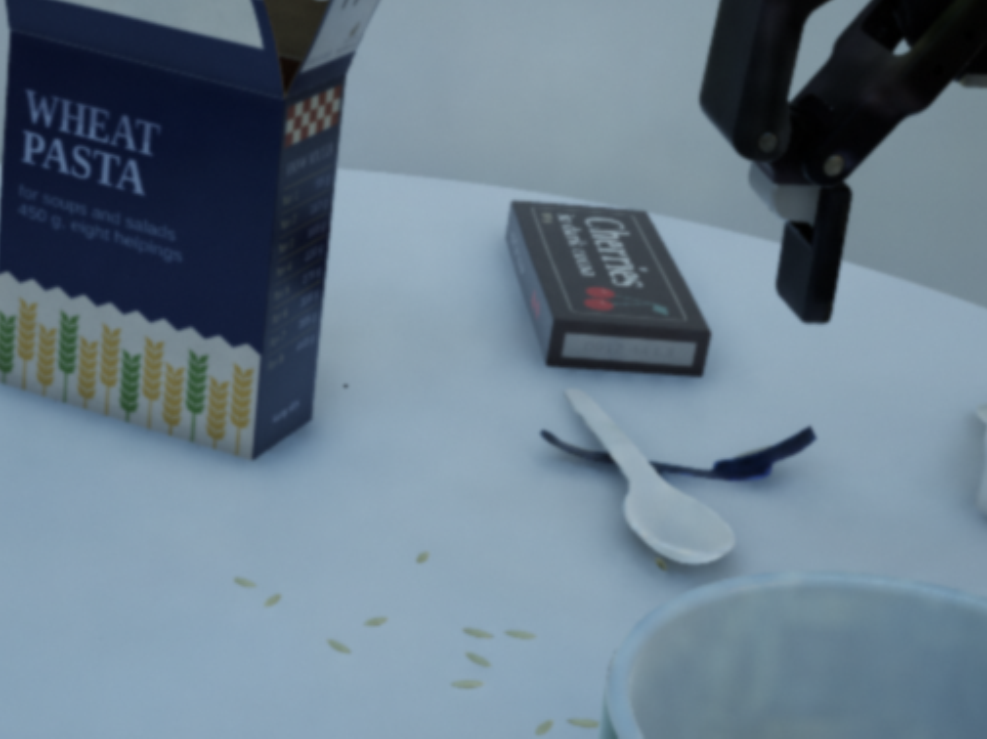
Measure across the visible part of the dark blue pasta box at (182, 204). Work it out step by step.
Physical span ≈ 11.4 cm
Endpoints: (2, 185), (329, 221)
Apparent span = √((329 − 2)² + (221 − 185)²) = 329 px
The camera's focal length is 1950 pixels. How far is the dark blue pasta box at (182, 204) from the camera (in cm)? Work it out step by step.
Depth = focal length × physical span / apparent span = 1950 × 11.4 / 329 = 67.6 cm
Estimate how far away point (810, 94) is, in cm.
47.0
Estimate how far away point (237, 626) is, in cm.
55.2
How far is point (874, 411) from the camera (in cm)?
75.0
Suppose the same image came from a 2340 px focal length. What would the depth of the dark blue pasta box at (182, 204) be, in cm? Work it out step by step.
Depth = focal length × physical span / apparent span = 2340 × 11.4 / 329 = 81.1 cm
